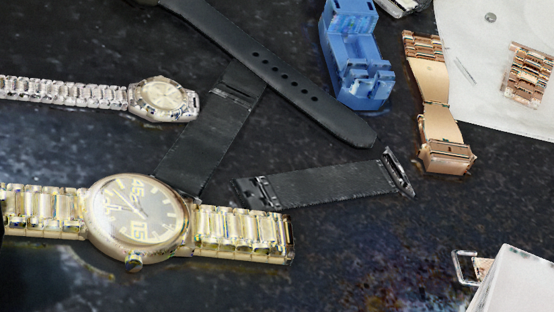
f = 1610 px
Q1. How long would a straight line from point column 201, row 15 to the black smartwatch at column 278, row 77 be? (Unit: inches)
A1. 2.2

Q2. How far does the black smartwatch at column 278, row 77 lie from the point of view of this shot? (Unit: inches)
A2. 32.1

Q3. What's the distance between the rose gold bracelet links at column 535, row 78 and the large gold bracelet watch at column 130, row 211? (Unit: inches)
A3. 10.4

Q4. I'd like the distance from the camera to the rose gold watch band at column 431, row 81. (Unit: inches)
A4. 33.3

Q5. Looking at this photo, what's the depth of the black mesh watch strap at column 306, row 194? (Unit: inches)
A5. 30.1

Q6. What's the range from the camera to the rose gold bracelet links at column 535, row 78? (Unit: inches)
A6. 34.2

